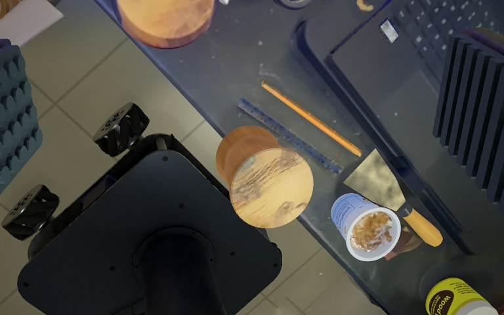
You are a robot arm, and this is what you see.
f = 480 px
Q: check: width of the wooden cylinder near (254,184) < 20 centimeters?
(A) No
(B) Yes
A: (B)
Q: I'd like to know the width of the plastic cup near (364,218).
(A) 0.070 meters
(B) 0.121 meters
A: (A)
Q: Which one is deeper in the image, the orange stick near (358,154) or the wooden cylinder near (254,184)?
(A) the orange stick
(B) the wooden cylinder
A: (A)
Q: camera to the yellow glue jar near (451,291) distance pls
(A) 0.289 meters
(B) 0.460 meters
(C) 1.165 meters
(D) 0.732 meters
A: (D)
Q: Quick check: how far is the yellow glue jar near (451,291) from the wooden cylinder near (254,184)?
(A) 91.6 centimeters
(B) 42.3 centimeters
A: (B)
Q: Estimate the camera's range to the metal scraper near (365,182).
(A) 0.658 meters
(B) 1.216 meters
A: (A)
